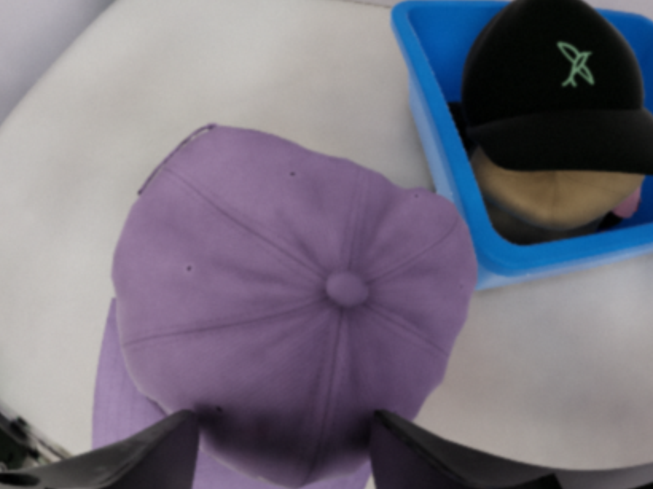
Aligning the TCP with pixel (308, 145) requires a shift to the right.
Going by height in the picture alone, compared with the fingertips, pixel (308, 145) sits higher.
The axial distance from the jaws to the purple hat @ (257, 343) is 1.7 centimetres.
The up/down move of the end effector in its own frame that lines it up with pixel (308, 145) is 4.8 centimetres down.
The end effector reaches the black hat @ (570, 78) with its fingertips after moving 22.9 centimetres to the right, 6.9 centimetres up and 21.9 centimetres forward.
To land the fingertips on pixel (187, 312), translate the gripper 3.3 centimetres to the left, 0.8 centimetres up and 3.3 centimetres forward.
